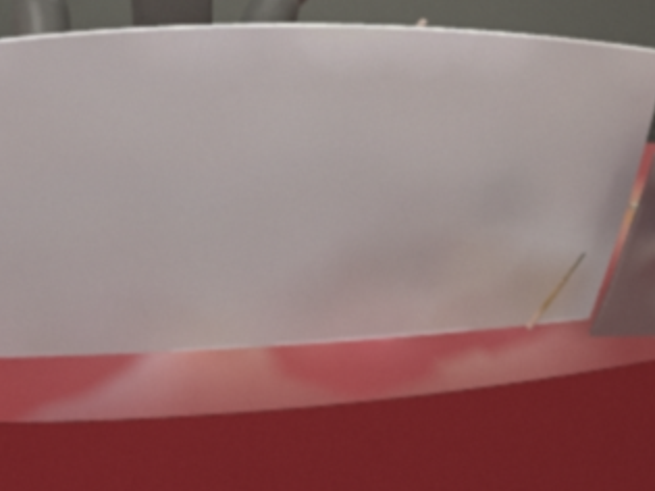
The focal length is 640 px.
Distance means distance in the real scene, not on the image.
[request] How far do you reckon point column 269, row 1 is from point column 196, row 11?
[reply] 27.4 centimetres.
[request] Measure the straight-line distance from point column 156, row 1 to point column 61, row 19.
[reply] 40.3 centimetres.
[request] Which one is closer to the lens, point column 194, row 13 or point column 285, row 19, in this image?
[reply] Point column 285, row 19.
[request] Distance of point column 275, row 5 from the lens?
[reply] 118.3 centimetres.
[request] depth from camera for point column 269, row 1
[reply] 118.5 centimetres.
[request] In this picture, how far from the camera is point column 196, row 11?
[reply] 137.7 centimetres.
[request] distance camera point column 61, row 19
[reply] 98.1 centimetres.
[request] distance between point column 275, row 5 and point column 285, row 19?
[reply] 3.5 centimetres.
